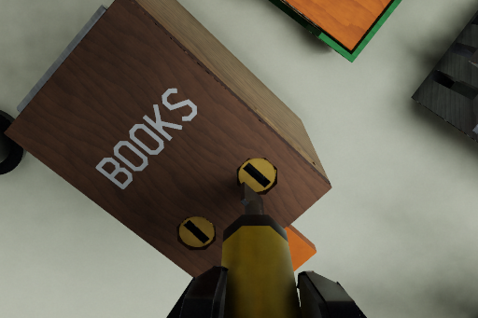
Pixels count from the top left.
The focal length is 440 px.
is it lined up with the large crate at pixel x=130, y=135 within 2 cm or not
(Y/N) -> N.
Tell me the along-axis distance from the gripper's tips to the large crate at pixel x=130, y=135. I need it in centimeters. Reply in plain English. -> Roughly 6.7 cm.
